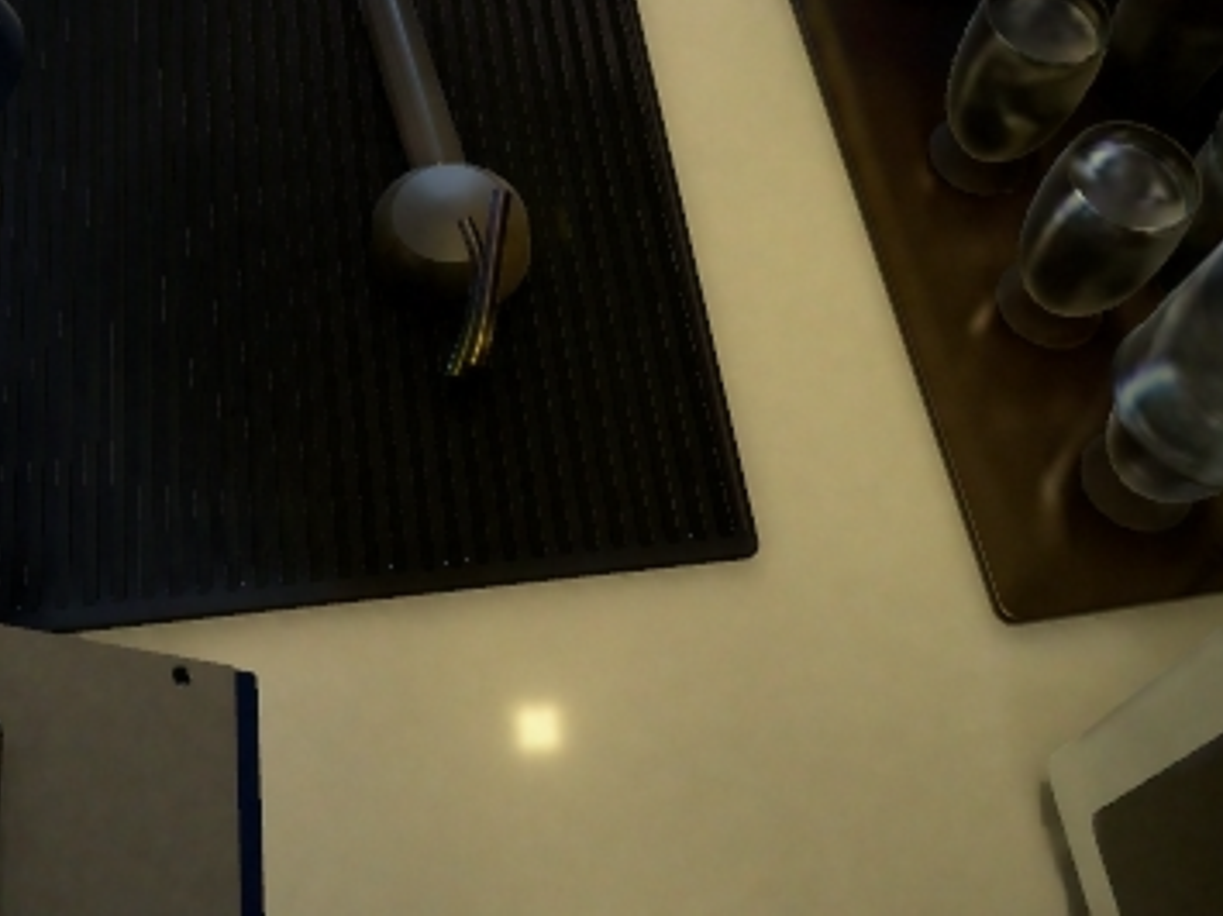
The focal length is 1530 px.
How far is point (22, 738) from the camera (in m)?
0.265
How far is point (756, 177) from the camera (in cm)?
74.4
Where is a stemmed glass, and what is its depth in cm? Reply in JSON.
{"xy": [980, 142], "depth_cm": 69.7}
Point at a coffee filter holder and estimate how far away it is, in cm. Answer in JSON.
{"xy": [480, 225], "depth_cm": 67.5}
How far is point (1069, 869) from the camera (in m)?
0.582
